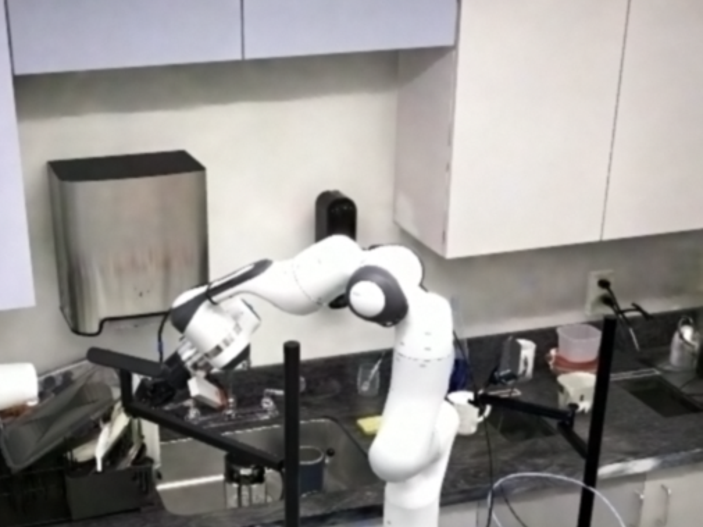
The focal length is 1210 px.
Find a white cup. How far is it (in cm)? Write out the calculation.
Position in the image: (4, 390)
Edge pixels: (9, 364), (12, 407)
Span in pixels = sqrt((12 - 9)^2 + (407 - 364)^2) = 43 px
Real span: about 10.1 cm
Depth = focal length * real span / span in pixels = 1210 * 10.1 / 43 = 284.2 cm
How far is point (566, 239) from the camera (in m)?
2.948
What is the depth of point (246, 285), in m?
2.347
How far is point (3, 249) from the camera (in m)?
2.544
